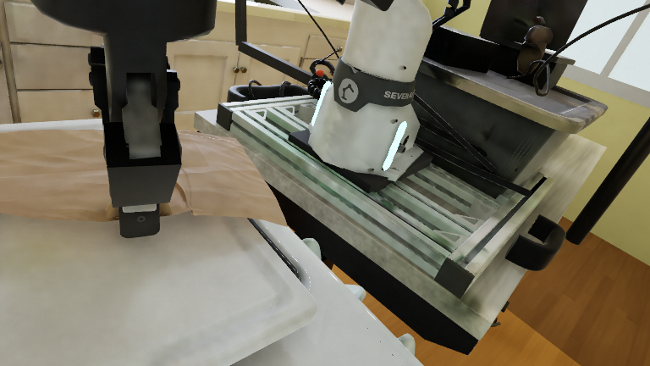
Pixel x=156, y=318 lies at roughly twenty-one centimetres from the camera.
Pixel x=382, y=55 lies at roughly forty-nine centimetres from the camera.
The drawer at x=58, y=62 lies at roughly one hundred thirty-two centimetres from the camera.
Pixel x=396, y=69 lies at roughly fifty centimetres from the camera.
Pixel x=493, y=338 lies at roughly one hundred sixty centimetres from the camera.
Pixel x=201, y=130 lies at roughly seventy-one centimetres from the camera.
